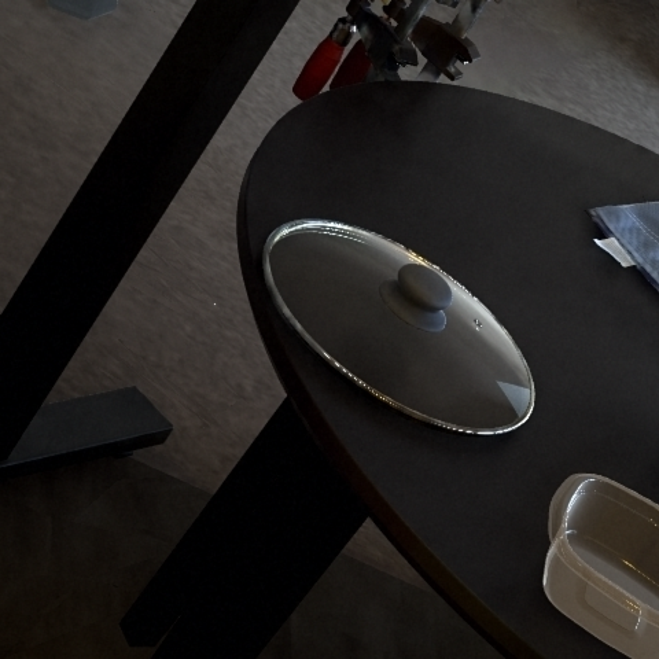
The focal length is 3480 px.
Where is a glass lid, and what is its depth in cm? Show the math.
Position in the image: (435, 321)
Opposite edges: (266, 242), (528, 416)
Span in the image = sqrt((528 - 266)**2 + (416 - 242)**2) = 315 px
Physical span ~ 26.8 cm
Distance = focal length * physical span / span in the image = 3480 * 26.8 / 315 = 296.1 cm
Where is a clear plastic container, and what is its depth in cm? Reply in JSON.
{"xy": [606, 571], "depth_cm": 286.3}
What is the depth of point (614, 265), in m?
3.336
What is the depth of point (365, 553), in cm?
416.5
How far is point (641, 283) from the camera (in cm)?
333.9
